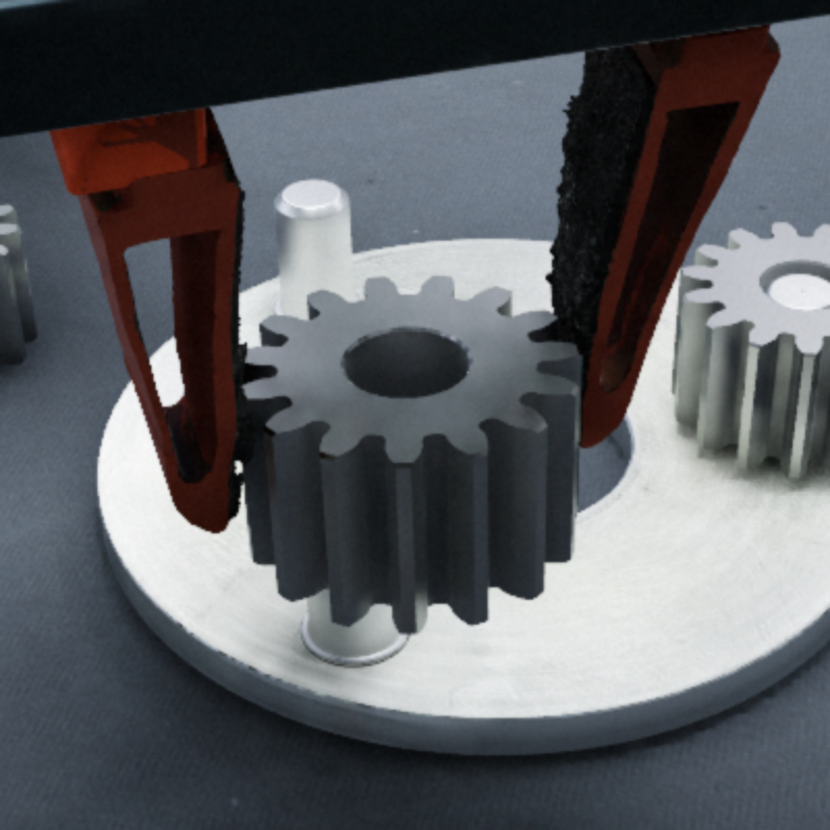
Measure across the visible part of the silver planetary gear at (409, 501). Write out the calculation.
True span ≈ 4.4 cm
Edges: (407, 634), (414, 294)
Span in pixels = √((414 − 407)² + (634 − 294)²) = 340 px
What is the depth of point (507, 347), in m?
0.23
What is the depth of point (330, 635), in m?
0.28
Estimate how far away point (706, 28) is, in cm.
16.8
